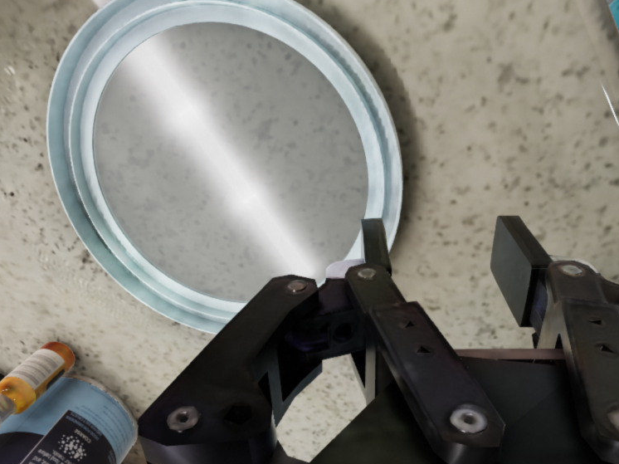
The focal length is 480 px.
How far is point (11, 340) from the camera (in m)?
0.35
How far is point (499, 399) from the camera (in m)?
0.09
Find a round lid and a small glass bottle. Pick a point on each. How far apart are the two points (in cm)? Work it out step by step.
Round lid: at (199, 154), depth: about 25.4 cm
Small glass bottle: at (29, 380), depth: about 30.4 cm
Offset across the image: about 17.7 cm
Depth offset = 30.4 - 25.4 = 5.0 cm
Total distance = sqrt(offset across the image^2 + depth offset^2) = sqrt(17.7^2 + 5.0^2) = 18.4 cm
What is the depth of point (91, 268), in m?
0.30
